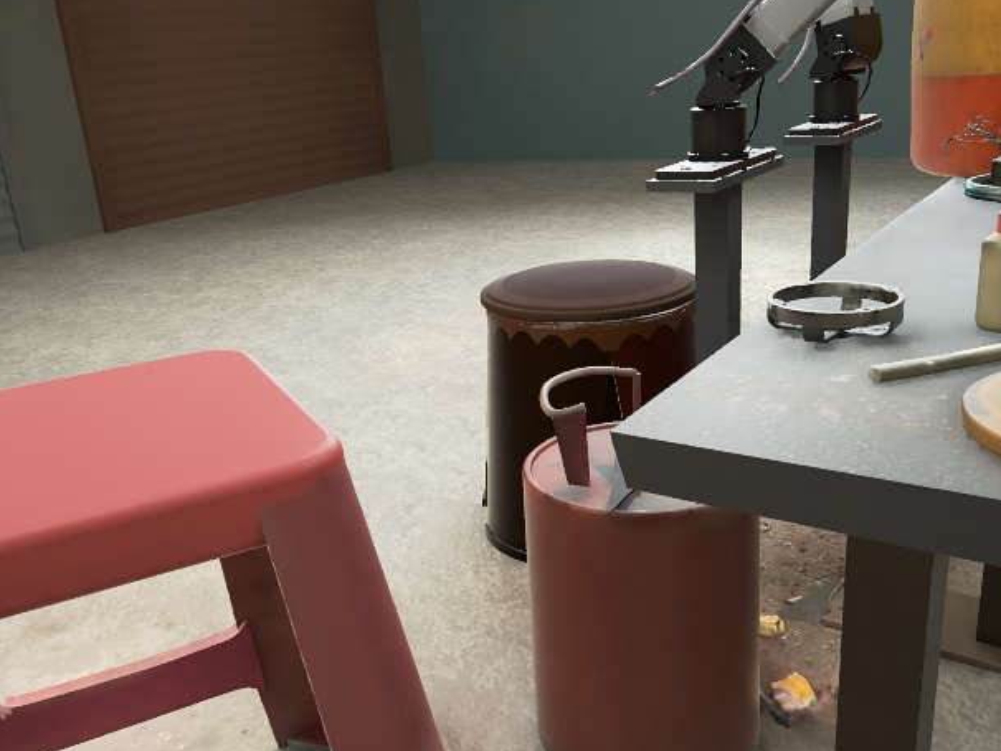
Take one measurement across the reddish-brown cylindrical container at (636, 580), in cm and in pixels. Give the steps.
True span ≈ 22.4 cm
Edges: (528, 587), (759, 575)
Span in the image = √((759 − 528)² + (587 − 575)²) = 231 px
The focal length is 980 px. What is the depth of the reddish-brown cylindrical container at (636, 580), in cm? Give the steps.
Distance = focal length × true span ÷ span in the image = 980 × 22.4 ÷ 231 = 95.0 cm
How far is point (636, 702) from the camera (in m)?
0.934
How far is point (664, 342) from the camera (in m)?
1.342
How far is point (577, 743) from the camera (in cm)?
98.6
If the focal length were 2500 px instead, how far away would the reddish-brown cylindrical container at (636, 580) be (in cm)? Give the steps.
Distance = focal length × true span ÷ span in the image = 2500 × 22.4 ÷ 231 = 242.4 cm
